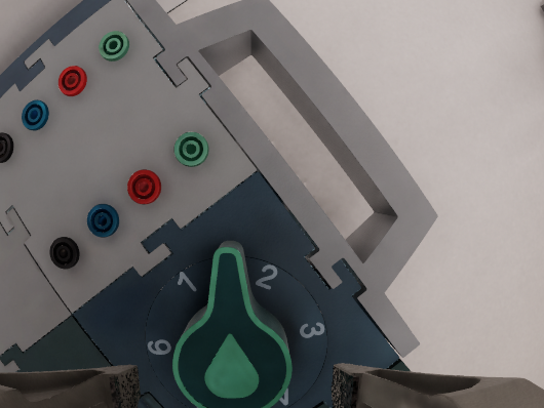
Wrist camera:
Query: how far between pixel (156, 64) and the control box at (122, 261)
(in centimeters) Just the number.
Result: 8.1
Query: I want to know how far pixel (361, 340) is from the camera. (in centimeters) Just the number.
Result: 14.7
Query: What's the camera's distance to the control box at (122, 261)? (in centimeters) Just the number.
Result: 14.2
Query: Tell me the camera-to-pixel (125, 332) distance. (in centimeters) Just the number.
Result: 14.3
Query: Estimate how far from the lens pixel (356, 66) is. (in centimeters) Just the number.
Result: 23.0
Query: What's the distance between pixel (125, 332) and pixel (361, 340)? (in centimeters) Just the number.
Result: 9.7
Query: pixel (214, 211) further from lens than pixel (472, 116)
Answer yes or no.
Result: No.
